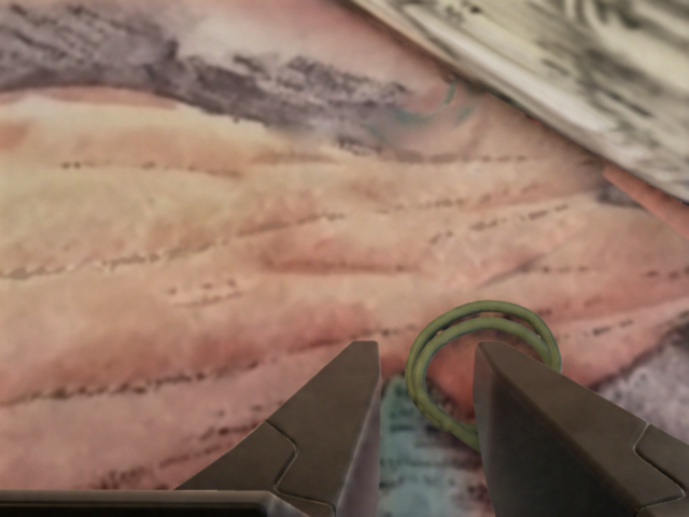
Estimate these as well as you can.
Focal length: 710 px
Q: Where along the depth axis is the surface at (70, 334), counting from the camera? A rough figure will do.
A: Around 13cm.
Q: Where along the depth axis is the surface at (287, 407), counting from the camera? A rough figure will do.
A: Around 8cm.
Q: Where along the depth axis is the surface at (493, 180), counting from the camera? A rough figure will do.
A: Around 13cm.
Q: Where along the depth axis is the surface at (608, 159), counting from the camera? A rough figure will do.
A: Around 13cm.
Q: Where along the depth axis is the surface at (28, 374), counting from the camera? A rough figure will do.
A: Around 13cm.
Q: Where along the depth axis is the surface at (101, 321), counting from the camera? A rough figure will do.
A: Around 13cm.
